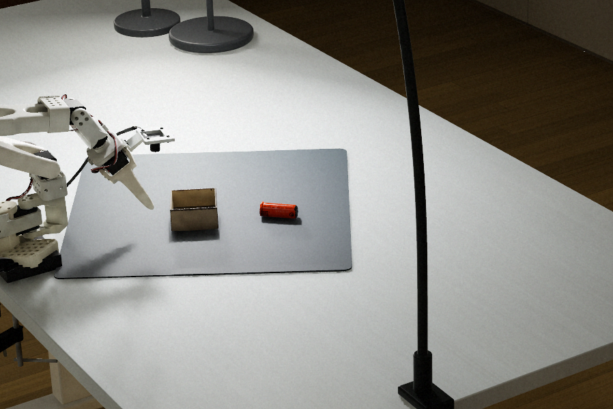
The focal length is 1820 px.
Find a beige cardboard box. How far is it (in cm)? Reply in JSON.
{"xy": [203, 214], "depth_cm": 251.0}
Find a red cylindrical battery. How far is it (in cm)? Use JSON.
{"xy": [267, 209], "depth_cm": 253.9}
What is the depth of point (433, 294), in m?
2.338
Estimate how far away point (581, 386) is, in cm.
362.7
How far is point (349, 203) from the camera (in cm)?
258.9
